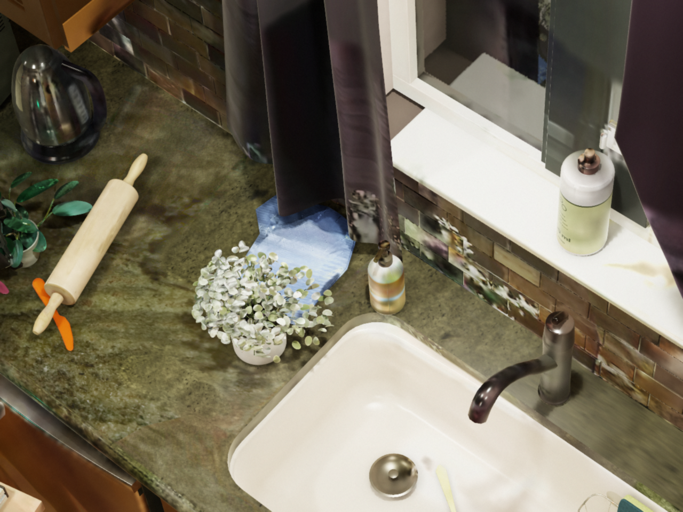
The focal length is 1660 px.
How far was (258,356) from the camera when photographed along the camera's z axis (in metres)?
2.78

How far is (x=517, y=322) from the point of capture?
2.92m

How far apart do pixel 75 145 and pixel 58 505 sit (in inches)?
29.92

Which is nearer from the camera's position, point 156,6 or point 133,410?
point 133,410

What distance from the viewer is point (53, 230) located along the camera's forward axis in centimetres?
310.0

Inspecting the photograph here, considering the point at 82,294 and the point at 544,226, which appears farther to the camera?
the point at 82,294

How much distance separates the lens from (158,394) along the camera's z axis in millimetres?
2882

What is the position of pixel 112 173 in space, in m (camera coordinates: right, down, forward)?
(-0.436, -0.158, 3.171)

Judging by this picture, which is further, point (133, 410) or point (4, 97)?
point (4, 97)

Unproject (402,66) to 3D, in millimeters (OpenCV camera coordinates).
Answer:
(103, -322, 2826)

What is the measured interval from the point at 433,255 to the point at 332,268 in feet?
0.61

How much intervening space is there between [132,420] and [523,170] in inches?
31.19

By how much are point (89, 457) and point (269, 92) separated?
0.71m

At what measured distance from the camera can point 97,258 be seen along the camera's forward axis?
3.01 m

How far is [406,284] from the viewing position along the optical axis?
2985 mm

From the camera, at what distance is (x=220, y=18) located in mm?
2925

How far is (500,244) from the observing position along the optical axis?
278.0 cm
